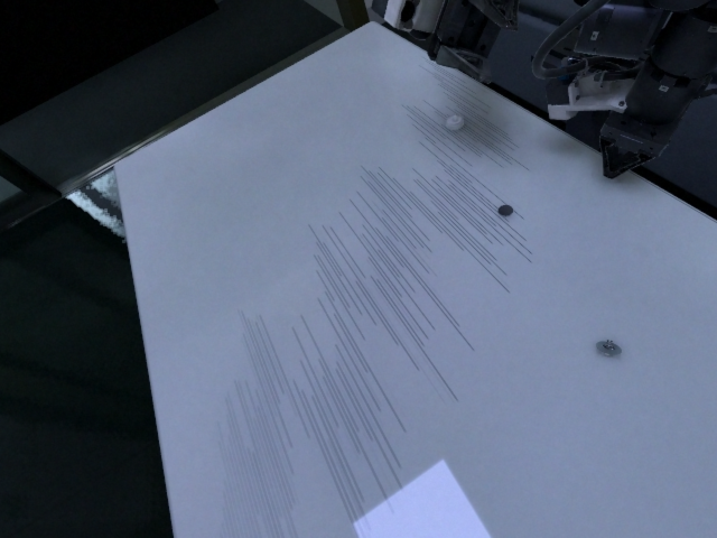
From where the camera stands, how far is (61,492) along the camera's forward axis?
1.026 metres

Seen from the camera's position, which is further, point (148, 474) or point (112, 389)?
point (112, 389)

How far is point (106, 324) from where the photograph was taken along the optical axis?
4.314 feet

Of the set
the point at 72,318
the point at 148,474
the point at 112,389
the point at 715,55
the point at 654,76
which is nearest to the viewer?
the point at 715,55

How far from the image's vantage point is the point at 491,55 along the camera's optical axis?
1.239 metres

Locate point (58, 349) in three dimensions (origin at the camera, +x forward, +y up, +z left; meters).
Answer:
(1.321, -0.270, 1.001)

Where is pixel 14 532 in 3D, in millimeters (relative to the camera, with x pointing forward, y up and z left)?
(1006, -672, 869)

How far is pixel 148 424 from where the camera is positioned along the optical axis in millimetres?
1054

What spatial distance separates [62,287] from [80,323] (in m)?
0.247

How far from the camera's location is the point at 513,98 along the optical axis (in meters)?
1.313

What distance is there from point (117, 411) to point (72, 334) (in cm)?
41.4

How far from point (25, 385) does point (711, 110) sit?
2.030 meters

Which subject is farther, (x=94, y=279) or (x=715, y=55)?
(x=94, y=279)

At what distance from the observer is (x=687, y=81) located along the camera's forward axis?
0.325m

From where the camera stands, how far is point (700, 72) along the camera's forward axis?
1.026ft

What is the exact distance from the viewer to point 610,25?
0.314 m

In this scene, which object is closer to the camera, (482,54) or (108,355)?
(482,54)

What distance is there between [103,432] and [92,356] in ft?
0.921

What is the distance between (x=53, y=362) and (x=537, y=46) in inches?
71.80

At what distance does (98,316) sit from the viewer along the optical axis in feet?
4.428

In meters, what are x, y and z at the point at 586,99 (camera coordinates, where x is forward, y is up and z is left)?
(0.413, 0.200, -0.271)

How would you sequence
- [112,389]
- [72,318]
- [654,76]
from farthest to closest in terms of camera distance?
[72,318] → [112,389] → [654,76]

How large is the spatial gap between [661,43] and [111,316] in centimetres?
155.3
